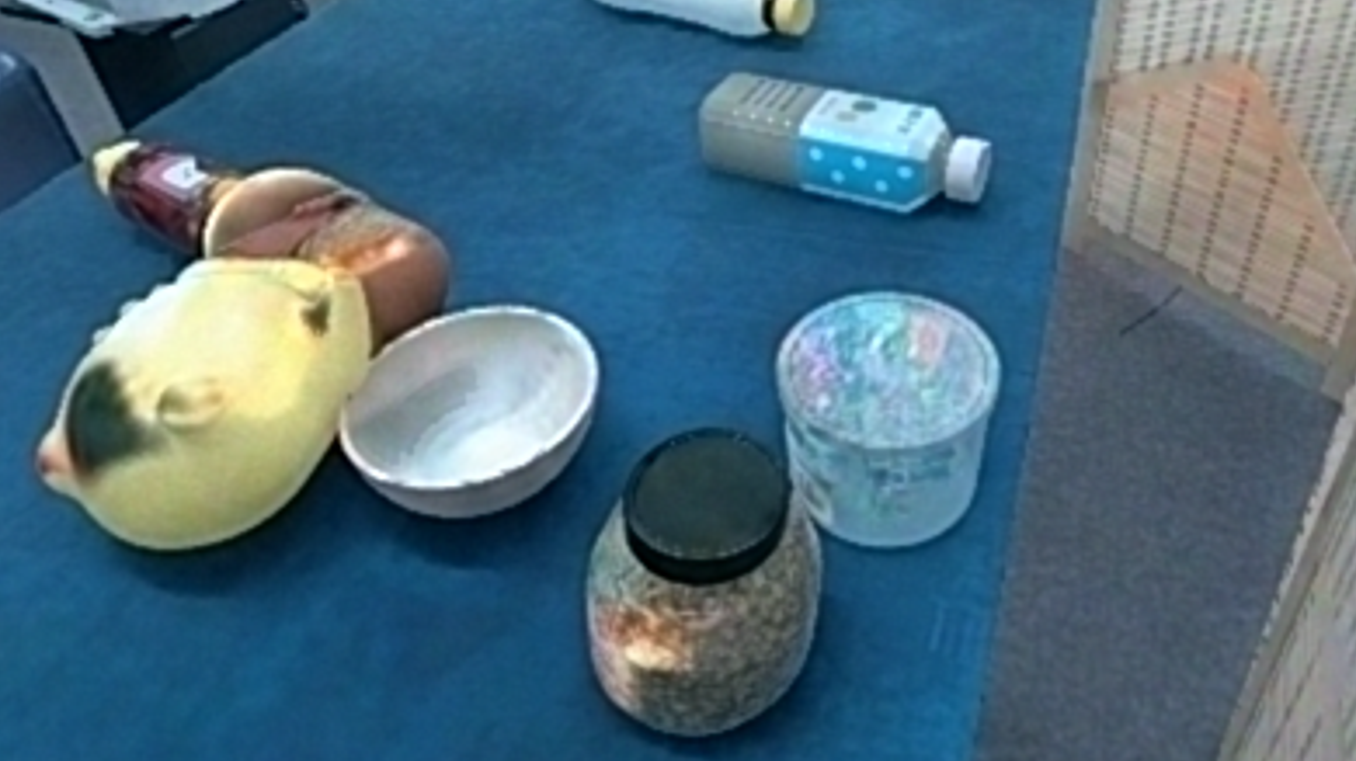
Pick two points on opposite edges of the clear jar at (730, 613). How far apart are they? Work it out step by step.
Actual size ≈ 8.7 cm
Opposite edges: (588, 622), (816, 609)
Size in pixels = √((816 − 588)² + (622 − 609)²) = 228 px
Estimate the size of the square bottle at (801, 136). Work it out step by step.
Actual size ≈ 17.5 cm
Opposite edges: (699, 116), (948, 166)
Size in pixels = √((948 − 699)² + (166 − 116)²) = 254 px
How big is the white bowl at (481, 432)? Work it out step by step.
Actual size ≈ 12.0 cm
Opposite edges: (340, 413), (590, 413)
Size in pixels = 590 − 340 = 250 px
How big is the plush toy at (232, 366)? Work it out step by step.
Actual size ≈ 18.8 cm
Opposite edges: (104, 525), (368, 201)
Size in pixels = √((368 − 104)² + (525 − 201)²) = 418 px
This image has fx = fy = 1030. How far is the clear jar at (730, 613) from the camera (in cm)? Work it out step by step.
Depth = focal length × actual size ÷ size in pixels = 1030 × 8.7 ÷ 228 = 39.3 cm
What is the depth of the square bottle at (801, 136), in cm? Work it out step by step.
Depth = focal length × actual size ÷ size in pixels = 1030 × 17.5 ÷ 254 = 71.0 cm
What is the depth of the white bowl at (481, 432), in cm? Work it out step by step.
Depth = focal length × actual size ÷ size in pixels = 1030 × 12.0 ÷ 250 = 49.4 cm
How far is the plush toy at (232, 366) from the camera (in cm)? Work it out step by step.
Depth = focal length × actual size ÷ size in pixels = 1030 × 18.8 ÷ 418 = 46.3 cm
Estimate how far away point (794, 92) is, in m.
0.71
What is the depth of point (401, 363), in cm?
52.2
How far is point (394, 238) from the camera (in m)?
0.53
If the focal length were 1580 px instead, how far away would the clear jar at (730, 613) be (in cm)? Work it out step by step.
Depth = focal length × actual size ÷ size in pixels = 1580 × 8.7 ÷ 228 = 60.3 cm
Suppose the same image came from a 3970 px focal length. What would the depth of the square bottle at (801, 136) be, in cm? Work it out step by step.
Depth = focal length × actual size ÷ size in pixels = 3970 × 17.5 ÷ 254 = 273.5 cm
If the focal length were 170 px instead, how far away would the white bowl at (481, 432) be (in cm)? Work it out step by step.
Depth = focal length × actual size ÷ size in pixels = 170 × 12.0 ÷ 250 = 8.2 cm
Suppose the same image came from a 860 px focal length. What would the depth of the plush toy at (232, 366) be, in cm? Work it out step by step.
Depth = focal length × actual size ÷ size in pixels = 860 × 18.8 ÷ 418 = 38.7 cm
